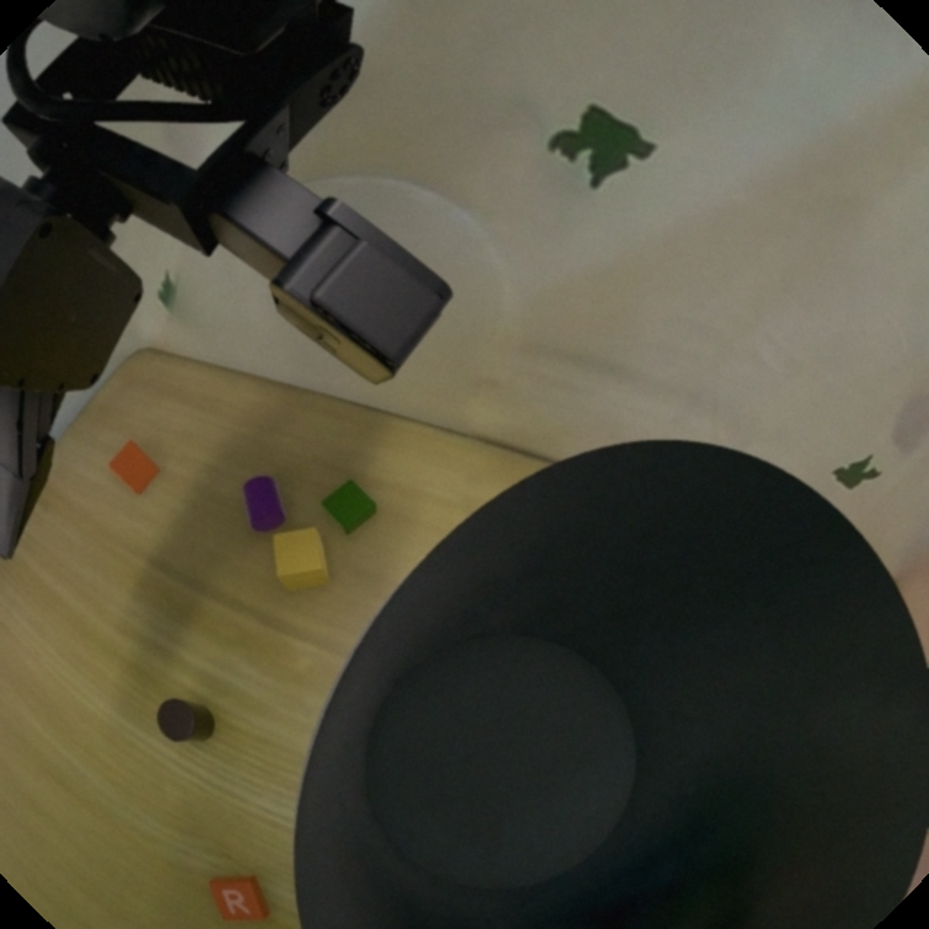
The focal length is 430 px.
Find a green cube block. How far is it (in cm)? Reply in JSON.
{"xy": [338, 502], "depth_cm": 30.3}
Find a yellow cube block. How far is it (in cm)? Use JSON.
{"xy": [296, 555], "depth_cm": 25.9}
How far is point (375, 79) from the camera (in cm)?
14.2
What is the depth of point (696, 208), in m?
0.176
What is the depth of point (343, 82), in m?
0.103
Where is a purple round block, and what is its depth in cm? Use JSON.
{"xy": [267, 507], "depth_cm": 27.8}
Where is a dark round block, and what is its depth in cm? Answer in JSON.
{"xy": [176, 726], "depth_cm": 17.7}
